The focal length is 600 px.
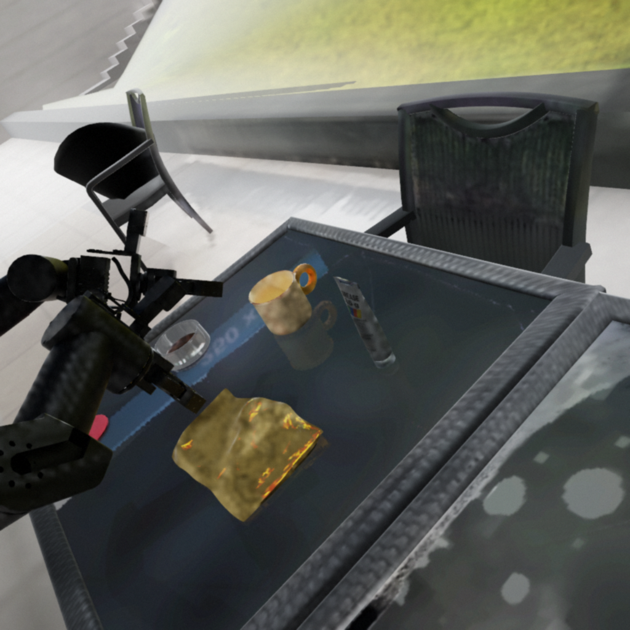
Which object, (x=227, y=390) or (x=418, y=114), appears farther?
(x=418, y=114)

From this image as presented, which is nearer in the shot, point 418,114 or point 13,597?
point 418,114

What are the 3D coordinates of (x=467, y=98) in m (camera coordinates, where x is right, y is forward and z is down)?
(0.303, 1.187, -0.428)

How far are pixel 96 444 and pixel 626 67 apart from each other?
7.727 ft

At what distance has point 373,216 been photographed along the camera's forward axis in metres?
2.875

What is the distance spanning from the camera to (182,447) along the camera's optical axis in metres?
0.962

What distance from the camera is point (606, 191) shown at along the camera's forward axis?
221.0cm

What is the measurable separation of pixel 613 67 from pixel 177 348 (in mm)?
2005

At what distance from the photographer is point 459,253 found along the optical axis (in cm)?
137.0

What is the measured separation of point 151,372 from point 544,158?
77.4cm

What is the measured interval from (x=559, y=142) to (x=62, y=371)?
2.875 feet

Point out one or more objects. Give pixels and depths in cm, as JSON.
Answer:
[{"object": "cream mug", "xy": [271, 297], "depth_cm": 113.6}, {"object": "crinkled gold sheet", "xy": [240, 479], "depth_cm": 85.2}, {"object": "small round dish", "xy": [191, 344], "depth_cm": 115.7}]

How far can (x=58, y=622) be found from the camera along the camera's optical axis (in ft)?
5.876

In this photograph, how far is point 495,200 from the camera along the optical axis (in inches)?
47.84

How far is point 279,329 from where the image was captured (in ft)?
3.552

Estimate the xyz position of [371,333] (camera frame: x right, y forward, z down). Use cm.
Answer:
(8.2, 86.3, 2.6)

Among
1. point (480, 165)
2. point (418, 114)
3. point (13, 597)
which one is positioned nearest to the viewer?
point (480, 165)

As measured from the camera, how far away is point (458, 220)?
1.327 metres
